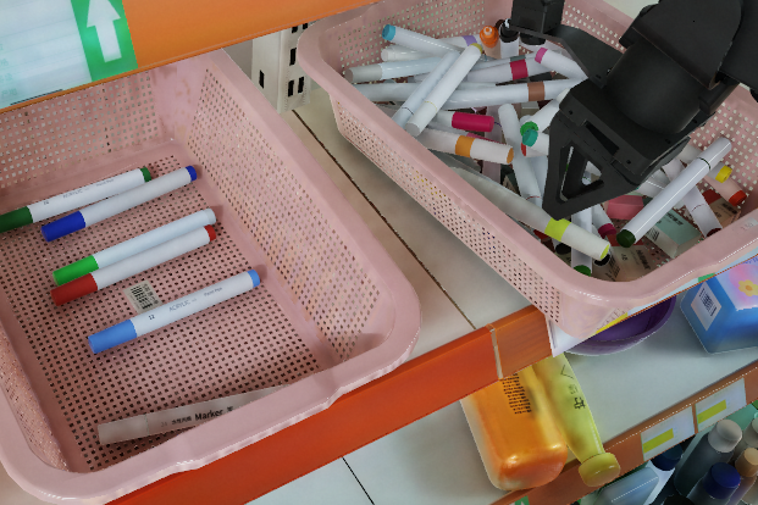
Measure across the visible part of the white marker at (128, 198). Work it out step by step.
Real size: about 12.8 cm
Opposite edges: (42, 235), (195, 171)
Apparent size = sqrt((195 - 42)^2 + (235 - 171)^2) = 166 px
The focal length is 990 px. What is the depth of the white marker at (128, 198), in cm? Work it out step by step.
Distance from the camera = focal length * real size / apparent size = 990 * 12.8 / 166 = 76.3 cm
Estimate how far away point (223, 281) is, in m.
0.707
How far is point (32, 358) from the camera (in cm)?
67.2
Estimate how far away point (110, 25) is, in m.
0.335
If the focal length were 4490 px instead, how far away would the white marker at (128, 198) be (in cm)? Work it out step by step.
Distance from the camera = focal length * real size / apparent size = 4490 * 12.8 / 166 = 346.2 cm
